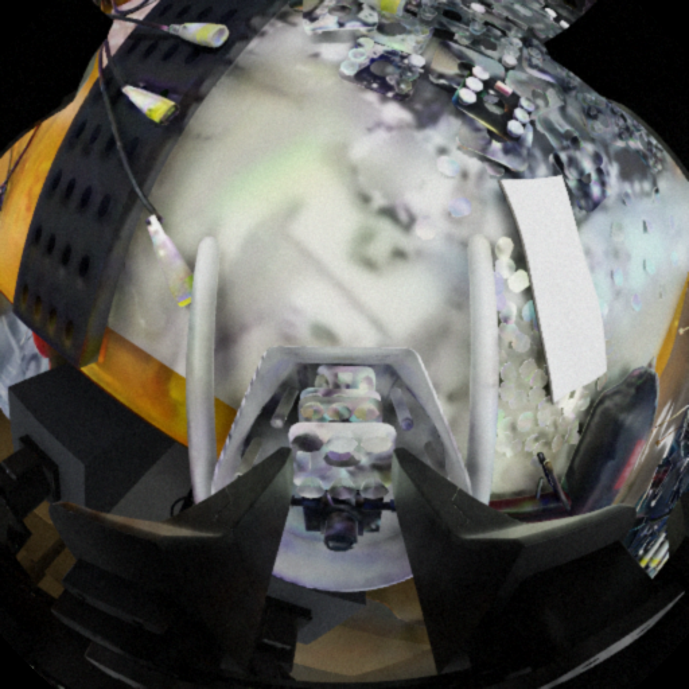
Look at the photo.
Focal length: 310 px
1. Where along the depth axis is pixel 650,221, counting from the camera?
5.6 inches
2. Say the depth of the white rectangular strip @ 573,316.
6.0 inches
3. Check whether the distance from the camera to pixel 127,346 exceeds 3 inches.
Yes
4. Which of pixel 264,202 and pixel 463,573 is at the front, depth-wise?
Pixel 463,573
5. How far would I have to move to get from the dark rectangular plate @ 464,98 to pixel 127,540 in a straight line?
8.4 inches
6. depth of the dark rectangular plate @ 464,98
4.9 inches
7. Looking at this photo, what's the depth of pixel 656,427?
6.7 inches
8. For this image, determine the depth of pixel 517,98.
4.9 inches
